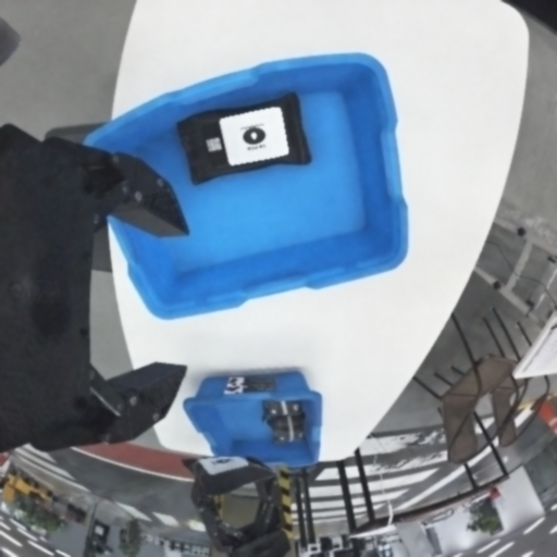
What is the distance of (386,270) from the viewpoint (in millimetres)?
293

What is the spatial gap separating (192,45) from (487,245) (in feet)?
5.316

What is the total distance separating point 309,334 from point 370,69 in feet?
1.250

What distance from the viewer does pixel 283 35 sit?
0.226 metres

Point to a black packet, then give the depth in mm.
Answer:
(256, 125), 248 mm

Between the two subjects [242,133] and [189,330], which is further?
[189,330]

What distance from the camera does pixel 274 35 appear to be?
8.88 inches

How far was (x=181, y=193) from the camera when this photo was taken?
1.034 ft

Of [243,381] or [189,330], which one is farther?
[243,381]

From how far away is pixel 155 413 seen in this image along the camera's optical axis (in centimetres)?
12.4

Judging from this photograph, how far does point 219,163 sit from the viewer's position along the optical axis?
0.908 feet

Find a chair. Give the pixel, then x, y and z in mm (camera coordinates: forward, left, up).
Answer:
(467,394), at (1223, -1105, -678)

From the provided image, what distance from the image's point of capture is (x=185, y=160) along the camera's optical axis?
0.295m

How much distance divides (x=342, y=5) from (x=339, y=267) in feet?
1.089

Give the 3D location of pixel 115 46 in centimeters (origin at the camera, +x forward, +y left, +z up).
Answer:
(69.0, 67.9, 97.0)

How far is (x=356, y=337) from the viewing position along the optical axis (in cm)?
44.8

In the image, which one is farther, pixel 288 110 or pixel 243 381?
pixel 243 381

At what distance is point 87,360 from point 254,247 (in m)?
0.298

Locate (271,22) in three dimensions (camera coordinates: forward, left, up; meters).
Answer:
(0.216, 0.008, 0.298)
